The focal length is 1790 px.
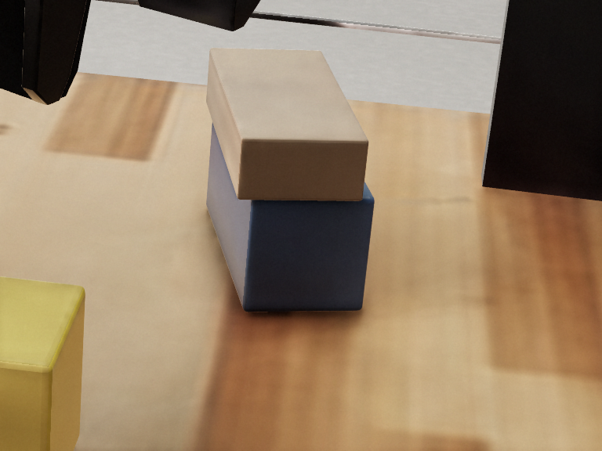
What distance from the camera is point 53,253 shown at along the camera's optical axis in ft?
1.411

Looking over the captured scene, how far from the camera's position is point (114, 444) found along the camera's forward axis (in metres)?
0.355

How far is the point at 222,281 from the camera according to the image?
1.392 ft

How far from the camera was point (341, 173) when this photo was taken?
15.61 inches

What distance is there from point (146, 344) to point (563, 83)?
14.7 centimetres

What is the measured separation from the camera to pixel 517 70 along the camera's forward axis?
1.558 ft

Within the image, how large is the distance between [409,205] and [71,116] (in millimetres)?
104

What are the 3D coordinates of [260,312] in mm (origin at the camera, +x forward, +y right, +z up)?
(411, -9, -20)

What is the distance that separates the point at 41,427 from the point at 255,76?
17.4 cm

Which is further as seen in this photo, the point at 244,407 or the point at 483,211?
the point at 483,211

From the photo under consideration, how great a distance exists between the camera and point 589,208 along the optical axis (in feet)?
1.585

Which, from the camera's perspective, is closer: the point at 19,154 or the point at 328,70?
the point at 328,70

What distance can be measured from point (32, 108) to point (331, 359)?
0.524 feet

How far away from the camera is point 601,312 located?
42.6 centimetres

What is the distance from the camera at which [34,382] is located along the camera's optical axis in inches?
10.35

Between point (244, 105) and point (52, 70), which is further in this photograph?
point (244, 105)

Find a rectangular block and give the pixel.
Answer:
(266, 120)

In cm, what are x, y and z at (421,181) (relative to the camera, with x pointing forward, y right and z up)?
(49.0, 3.3, 1.2)
